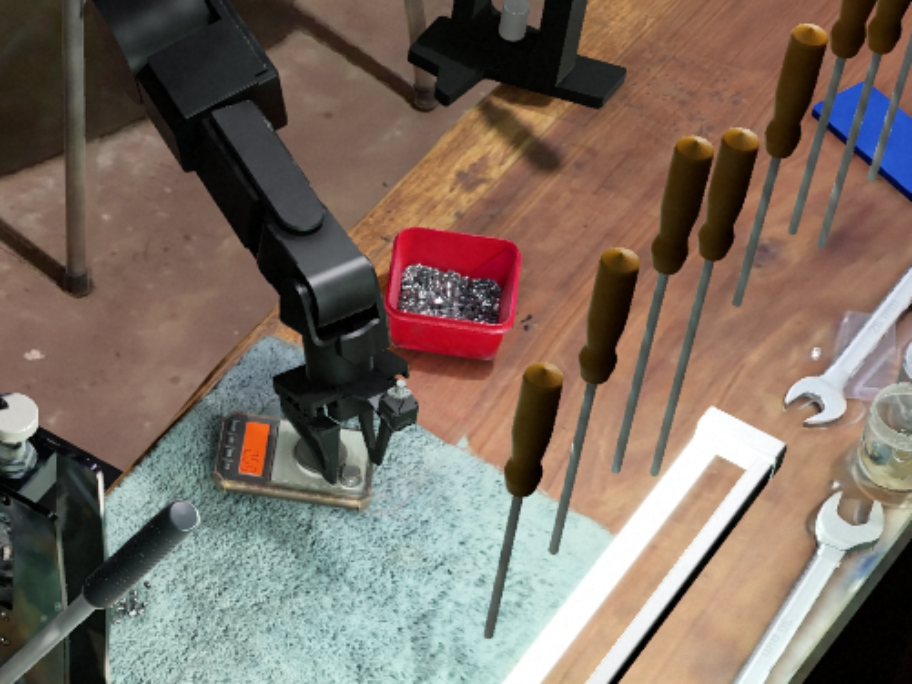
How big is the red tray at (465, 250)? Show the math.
True size ~ 11.9 cm
Edge pixels: (386, 283), (516, 302)
Size in pixels = sqrt((516 - 386)**2 + (302 - 283)**2) = 131 px
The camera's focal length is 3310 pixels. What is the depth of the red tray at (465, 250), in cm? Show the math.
Depth = focal length * true size / size in pixels = 3310 * 11.9 / 131 = 300.7 cm
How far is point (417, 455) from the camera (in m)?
2.927
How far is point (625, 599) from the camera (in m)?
2.844
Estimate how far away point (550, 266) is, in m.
3.098
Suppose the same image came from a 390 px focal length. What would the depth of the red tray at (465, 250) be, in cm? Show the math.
Depth = focal length * true size / size in pixels = 390 * 11.9 / 131 = 35.4 cm
